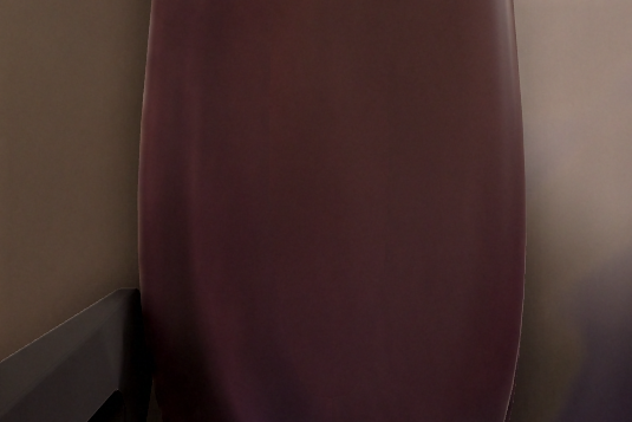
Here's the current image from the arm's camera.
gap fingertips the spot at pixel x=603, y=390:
3.8 centimetres
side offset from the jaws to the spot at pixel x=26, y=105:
left by 6.6 centimetres
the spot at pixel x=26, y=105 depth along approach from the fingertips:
4.6 centimetres
